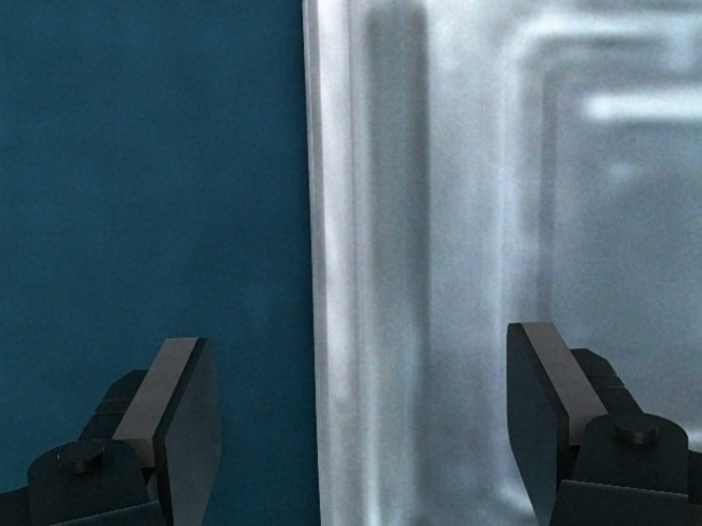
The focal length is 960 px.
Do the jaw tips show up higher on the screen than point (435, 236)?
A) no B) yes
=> A
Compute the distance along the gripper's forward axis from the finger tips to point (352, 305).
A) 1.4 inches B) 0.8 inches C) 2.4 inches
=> A
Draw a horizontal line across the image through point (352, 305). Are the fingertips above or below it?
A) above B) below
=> B
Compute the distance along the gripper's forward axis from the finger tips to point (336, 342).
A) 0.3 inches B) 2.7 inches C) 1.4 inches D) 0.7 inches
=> C
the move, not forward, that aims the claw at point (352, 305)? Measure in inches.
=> Left by 0.1 inches / up by 0.1 inches.
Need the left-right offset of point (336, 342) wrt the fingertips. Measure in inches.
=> Left by 0.2 inches.
